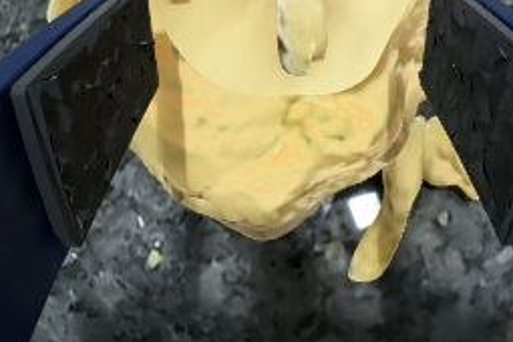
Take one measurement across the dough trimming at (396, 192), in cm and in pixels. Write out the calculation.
Real span ≈ 6.7 cm
Edge pixels: (366, 281), (422, 116)
Span in the image = sqrt((422 - 366)^2 + (281 - 116)^2) = 174 px
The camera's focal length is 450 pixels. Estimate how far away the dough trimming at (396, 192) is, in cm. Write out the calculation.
Distance from the camera = focal length * real span / span in the image = 450 * 6.7 / 174 = 17.3 cm
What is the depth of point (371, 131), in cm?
13.1
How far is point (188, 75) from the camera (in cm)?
12.0
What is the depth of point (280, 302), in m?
0.167
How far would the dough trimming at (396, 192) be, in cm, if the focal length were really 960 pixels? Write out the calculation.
Distance from the camera = focal length * real span / span in the image = 960 * 6.7 / 174 = 37.0 cm
